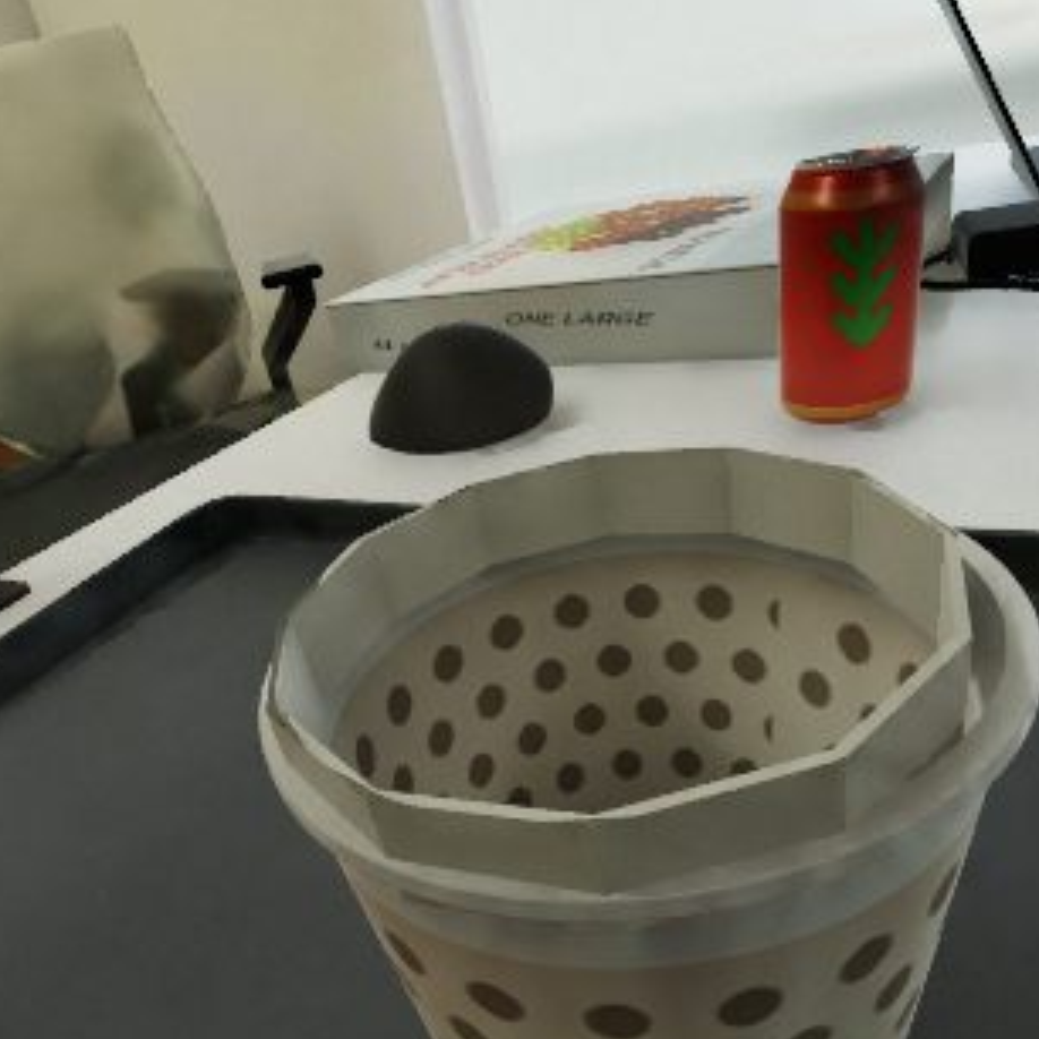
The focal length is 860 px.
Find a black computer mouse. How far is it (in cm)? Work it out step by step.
Location: (422, 402)
Endpoints: (381, 388), (552, 388)
Size in pixels = 552 - 381 = 171 px
Physical size ~ 10.7 cm
Depth = focal length * physical size / size in pixels = 860 * 10.7 / 171 = 53.8 cm
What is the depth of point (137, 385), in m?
1.467
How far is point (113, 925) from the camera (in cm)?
23.1
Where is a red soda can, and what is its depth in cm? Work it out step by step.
Location: (857, 361)
Endpoints: (852, 149), (852, 420)
Size in pixels = 420 - 149 = 271 px
Physical size ~ 13.2 cm
Depth = focal length * physical size / size in pixels = 860 * 13.2 / 271 = 41.9 cm
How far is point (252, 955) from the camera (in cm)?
21.4
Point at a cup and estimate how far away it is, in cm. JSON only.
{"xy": [572, 769], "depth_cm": 15.7}
